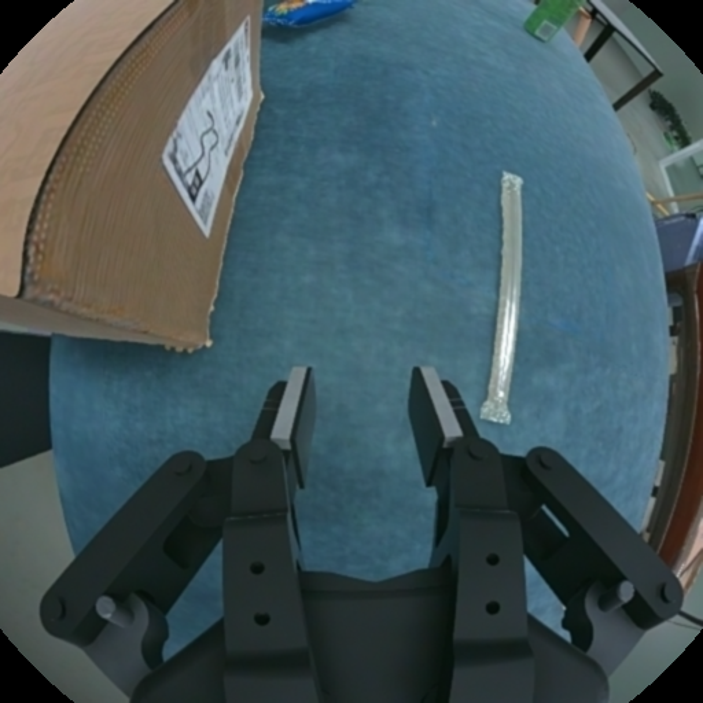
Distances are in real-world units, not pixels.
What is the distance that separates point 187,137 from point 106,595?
0.153 m

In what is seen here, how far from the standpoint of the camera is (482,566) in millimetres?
39

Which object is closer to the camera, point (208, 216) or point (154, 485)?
point (154, 485)

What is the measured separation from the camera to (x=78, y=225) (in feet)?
0.165

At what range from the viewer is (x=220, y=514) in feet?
0.215

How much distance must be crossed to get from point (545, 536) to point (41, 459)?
5.056 ft

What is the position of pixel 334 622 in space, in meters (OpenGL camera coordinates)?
(-0.003, -0.044, -0.036)

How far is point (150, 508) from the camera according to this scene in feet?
0.167

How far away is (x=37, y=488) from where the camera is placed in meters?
0.732

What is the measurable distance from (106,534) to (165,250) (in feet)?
0.344

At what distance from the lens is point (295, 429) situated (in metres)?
0.078

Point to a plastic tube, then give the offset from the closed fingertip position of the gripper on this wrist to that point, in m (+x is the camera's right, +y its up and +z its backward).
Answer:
(511, 289), offset (0.117, 0.064, -0.103)

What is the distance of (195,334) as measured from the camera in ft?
0.520

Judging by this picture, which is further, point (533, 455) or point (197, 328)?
point (197, 328)

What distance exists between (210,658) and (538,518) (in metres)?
0.085

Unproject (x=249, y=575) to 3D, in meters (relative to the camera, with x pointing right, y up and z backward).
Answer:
(-0.016, -0.036, -0.038)

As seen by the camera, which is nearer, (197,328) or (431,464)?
(431,464)

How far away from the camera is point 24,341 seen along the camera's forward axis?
0.645 feet
